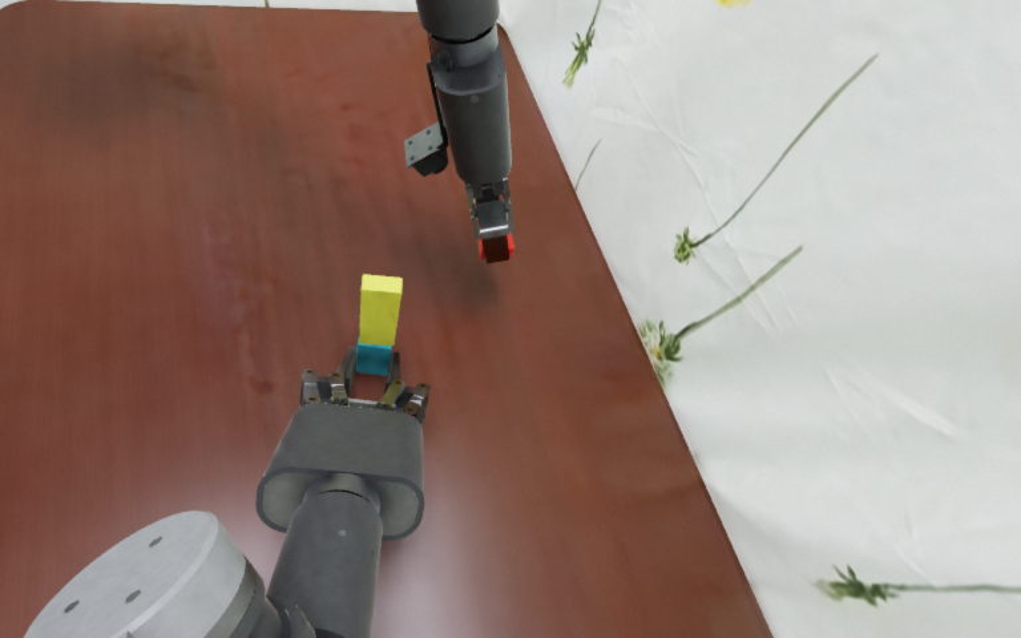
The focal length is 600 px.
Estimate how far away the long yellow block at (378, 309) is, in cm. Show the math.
Actual size: about 2.8 cm
Opposite edges: (360, 308), (398, 312)
Apparent size = sqrt((398 - 360)^2 + (312 - 308)^2) = 38 px
Depth = focal length * actual size / apparent size = 600 * 2.8 / 38 = 44.2 cm
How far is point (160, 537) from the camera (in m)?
0.185
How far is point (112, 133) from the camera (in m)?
0.614
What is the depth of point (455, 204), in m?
0.675
